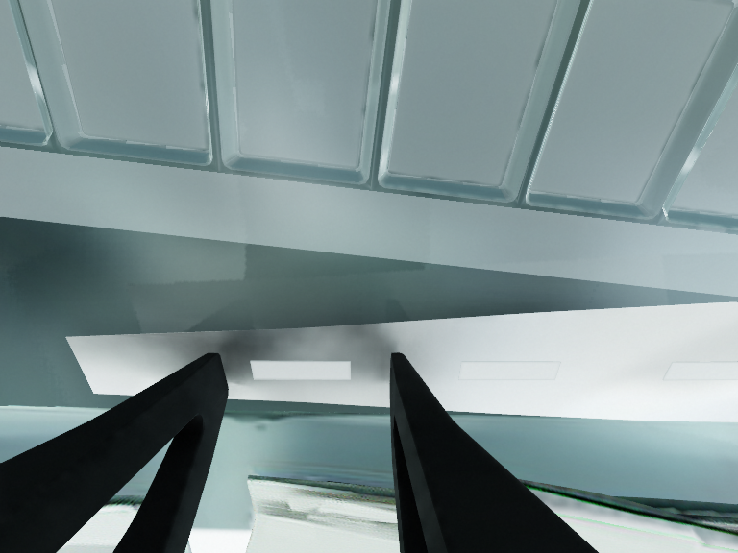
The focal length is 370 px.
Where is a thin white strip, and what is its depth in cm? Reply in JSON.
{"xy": [284, 371], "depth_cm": 9.8}
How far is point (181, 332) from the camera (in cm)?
9.3
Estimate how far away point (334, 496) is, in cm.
12.3
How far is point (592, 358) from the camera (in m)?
0.097
